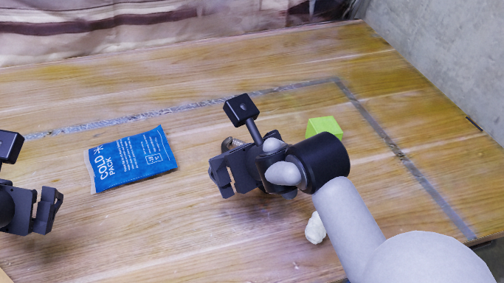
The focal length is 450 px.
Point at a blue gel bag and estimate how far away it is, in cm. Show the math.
Pixel: (117, 158)
Edges: (88, 172), (169, 145)
Span in the image = sqrt((169 - 88)**2 + (172 - 145)**2) = 85 px
Physical span ~ 16.3 cm
Distance from the camera = focal length * physical span / span in the image = 450 * 16.3 / 85 = 86.3 cm
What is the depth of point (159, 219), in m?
0.794
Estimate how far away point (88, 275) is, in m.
0.711
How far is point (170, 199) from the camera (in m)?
0.828
